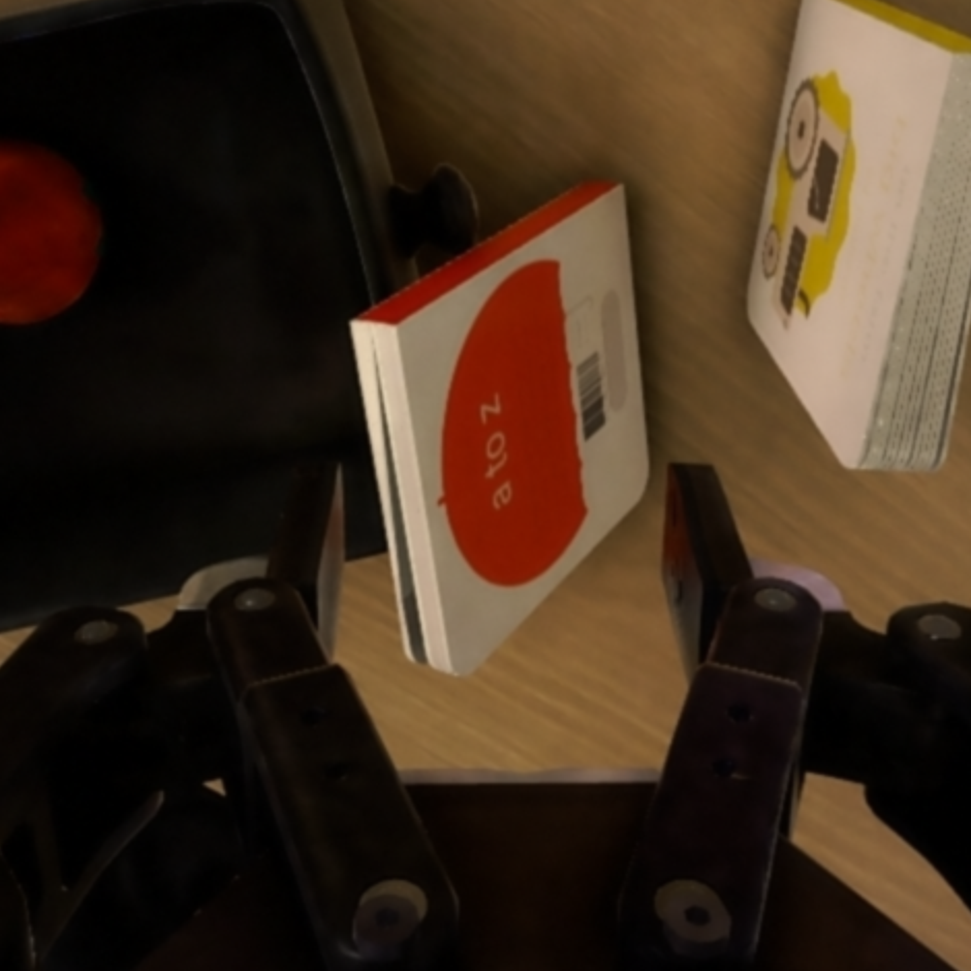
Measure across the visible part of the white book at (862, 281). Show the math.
Real size ~ 9.3 cm
Edges: (832, 452), (911, 14)
Apparent size = sqrt((911 - 832)**2 + (452 - 14)**2) = 445 px
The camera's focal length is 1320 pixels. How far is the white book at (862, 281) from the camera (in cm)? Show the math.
Depth = focal length * real size / apparent size = 1320 * 9.3 / 445 = 27.6 cm
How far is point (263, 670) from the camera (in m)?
0.151
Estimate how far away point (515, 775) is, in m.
0.141
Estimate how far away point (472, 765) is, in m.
0.418
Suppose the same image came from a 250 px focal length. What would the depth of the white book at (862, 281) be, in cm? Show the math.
Depth = focal length * real size / apparent size = 250 * 9.3 / 445 = 5.2 cm
